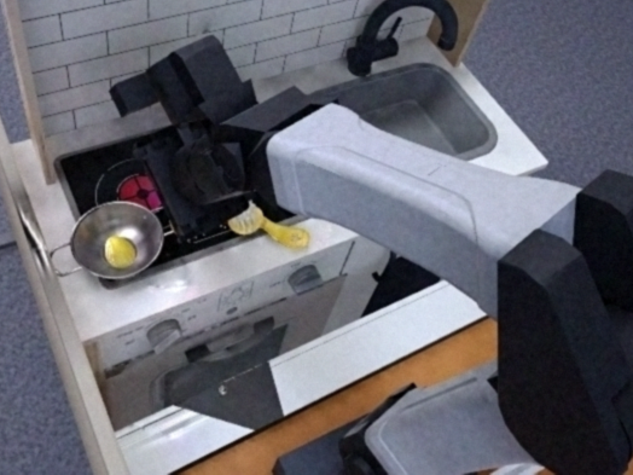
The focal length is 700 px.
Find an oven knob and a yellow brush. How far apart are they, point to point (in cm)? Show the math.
Oven knob: pixel (305, 277), depth ≈ 83.0 cm
Yellow brush: pixel (251, 224), depth ≈ 79.1 cm
Gap in the image plane ≈ 9.0 cm
Depth gap = 83.0 - 79.1 = 3.9 cm
Straight-line distance = √(gap in the image plane² + depth gap²) = √(9.0² + 3.9²) = 9.8 cm
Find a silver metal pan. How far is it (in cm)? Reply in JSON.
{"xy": [103, 225], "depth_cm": 77.4}
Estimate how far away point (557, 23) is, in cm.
217.1
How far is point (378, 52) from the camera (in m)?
0.970
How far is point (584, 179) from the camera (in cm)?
179.6
